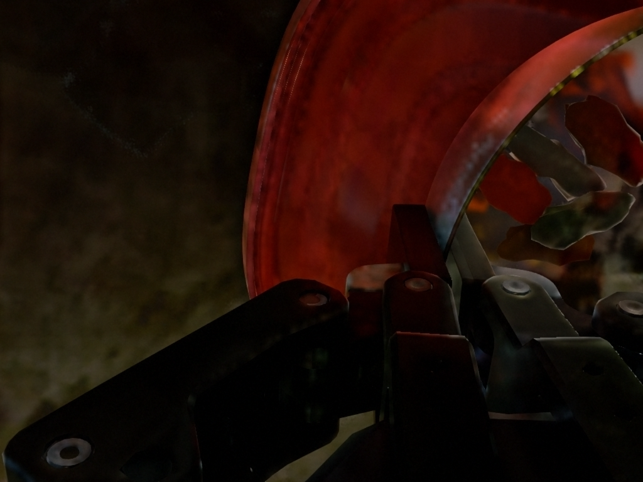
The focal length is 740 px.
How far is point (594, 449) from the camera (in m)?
0.09
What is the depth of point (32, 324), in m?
0.23
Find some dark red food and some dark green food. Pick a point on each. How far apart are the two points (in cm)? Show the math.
Dark red food: pixel (615, 136), depth: about 20.1 cm
Dark green food: pixel (569, 218), depth: about 20.4 cm
Difference in the image plane: about 2.5 cm
Depth difference = 20.4 - 20.1 = 0.3 cm
Straight-line distance = sqrt(difference in the image plane^2 + depth difference^2) = sqrt(2.5^2 + 0.3^2) = 2.5 cm
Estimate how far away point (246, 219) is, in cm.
21.8
